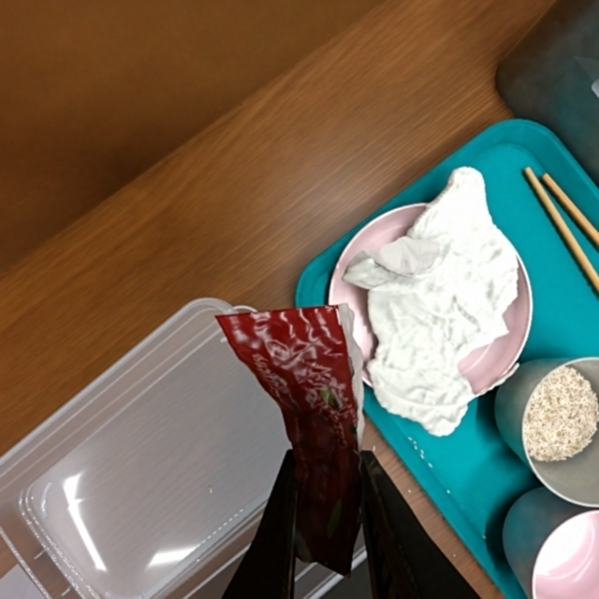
Input: Is pixel (x=133, y=234) less than 20 in out from the lens? Yes or no?
Output: yes
Input: Could you check if the grey bowl near (x=568, y=484) is closer to the camera than 4 in? Yes or no?
Output: no
Input: In this photo, does the white crumpled napkin near (x=460, y=255) lie less than 20 in from the point the shot was taken from? Yes or no?
Output: yes
Input: What's the distance from my viewpoint to pixel (x=551, y=80) in inches?
Output: 9.0 in
